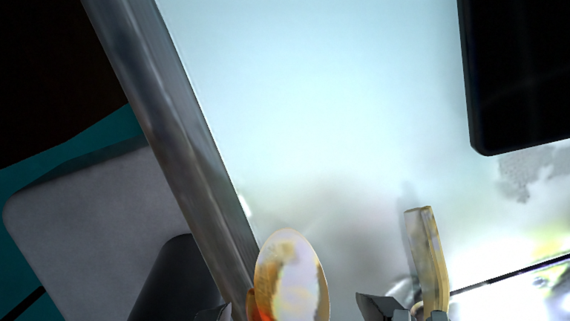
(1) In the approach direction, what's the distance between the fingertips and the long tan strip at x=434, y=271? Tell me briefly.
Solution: 2.1 cm forward.
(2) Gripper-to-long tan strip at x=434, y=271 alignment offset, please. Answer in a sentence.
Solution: I'd say 9.2 cm to the right and 1.1 cm up.
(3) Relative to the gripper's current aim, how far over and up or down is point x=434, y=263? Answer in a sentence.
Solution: That's 9.0 cm to the right and 1.7 cm up.
